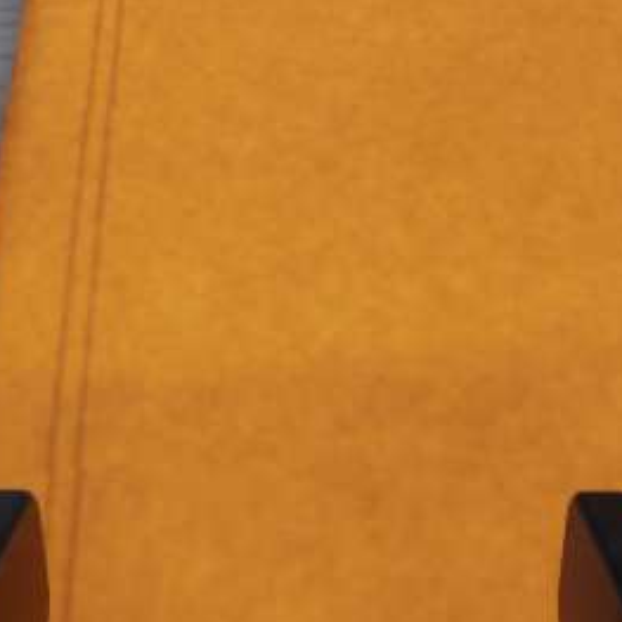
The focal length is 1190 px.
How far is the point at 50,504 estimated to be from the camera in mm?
163

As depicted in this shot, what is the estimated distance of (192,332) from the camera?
179 millimetres

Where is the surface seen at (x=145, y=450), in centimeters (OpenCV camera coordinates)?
(-2.3, 2.0, 16.8)

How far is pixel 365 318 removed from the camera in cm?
18.0

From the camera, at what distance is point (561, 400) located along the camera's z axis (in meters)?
0.171

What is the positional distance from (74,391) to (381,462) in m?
0.046

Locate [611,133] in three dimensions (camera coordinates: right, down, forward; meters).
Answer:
(0.051, -0.030, 0.201)

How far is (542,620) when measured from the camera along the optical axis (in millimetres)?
153

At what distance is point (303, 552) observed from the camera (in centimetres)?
15.9

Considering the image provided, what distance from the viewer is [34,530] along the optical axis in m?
0.077

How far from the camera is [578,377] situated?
174mm

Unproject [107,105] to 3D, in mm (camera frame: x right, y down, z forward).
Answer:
(-35, -36, 207)

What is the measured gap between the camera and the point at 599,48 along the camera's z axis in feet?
0.698
